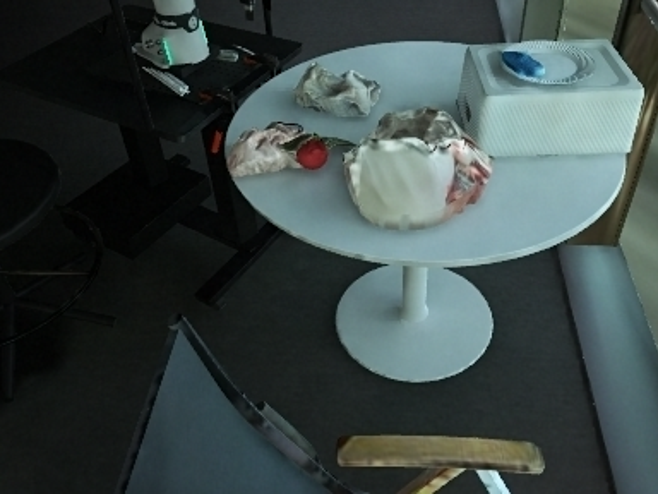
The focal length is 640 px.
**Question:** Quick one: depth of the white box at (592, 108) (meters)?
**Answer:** 1.45 meters.

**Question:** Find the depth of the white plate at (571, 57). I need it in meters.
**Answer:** 1.55 meters.

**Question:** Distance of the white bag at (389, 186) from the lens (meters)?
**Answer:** 1.33 meters.

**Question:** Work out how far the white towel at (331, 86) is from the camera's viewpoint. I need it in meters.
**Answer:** 1.73 meters.

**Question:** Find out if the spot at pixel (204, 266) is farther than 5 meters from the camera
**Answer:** No.

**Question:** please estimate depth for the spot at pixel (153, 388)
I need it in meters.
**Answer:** 0.82 meters.

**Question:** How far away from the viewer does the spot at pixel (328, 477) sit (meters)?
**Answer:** 1.14 meters.

